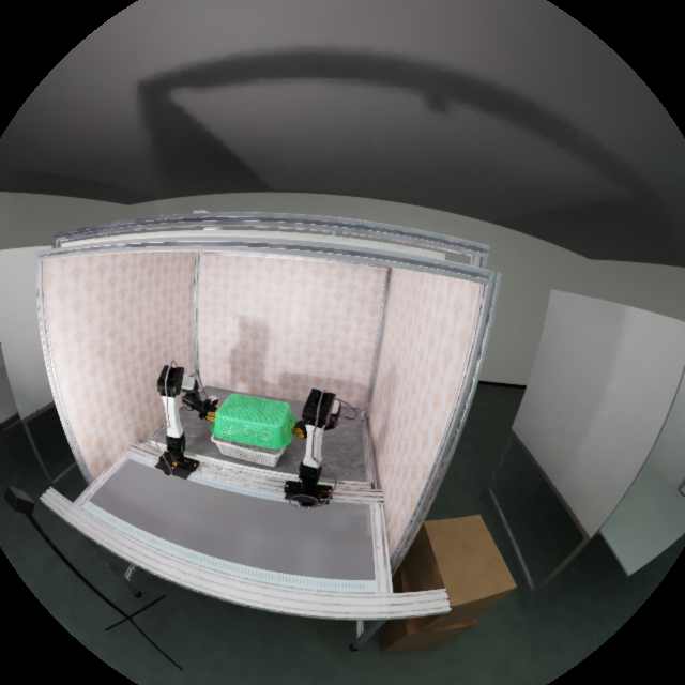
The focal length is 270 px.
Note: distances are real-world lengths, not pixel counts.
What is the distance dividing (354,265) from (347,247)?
1.095 m

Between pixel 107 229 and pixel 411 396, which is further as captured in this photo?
pixel 411 396

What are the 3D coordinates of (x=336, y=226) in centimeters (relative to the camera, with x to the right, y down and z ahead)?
(-1.2, -23.6, 52.4)

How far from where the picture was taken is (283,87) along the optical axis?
3.771ft

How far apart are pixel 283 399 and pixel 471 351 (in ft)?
4.740

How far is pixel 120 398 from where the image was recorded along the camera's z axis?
0.966 m

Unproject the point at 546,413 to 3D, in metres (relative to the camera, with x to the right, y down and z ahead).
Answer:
(1.270, 0.443, 1.344)

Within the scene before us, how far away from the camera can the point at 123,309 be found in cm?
95.1

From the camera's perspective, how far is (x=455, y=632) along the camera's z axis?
626 millimetres

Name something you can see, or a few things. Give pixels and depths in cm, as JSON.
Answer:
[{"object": "green plastic basket", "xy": [236, 414], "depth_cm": 111.0}]

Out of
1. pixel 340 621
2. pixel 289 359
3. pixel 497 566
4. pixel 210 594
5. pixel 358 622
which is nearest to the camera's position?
pixel 210 594

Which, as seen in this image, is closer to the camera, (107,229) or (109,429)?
(107,229)

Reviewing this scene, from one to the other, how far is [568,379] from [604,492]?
0.684m

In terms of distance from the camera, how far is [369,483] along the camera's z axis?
3.745ft

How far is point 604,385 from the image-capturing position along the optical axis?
90.0 centimetres

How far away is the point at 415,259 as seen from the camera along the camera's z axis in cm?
46.8

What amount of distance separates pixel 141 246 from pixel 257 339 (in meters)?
1.238

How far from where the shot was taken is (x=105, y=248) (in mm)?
465
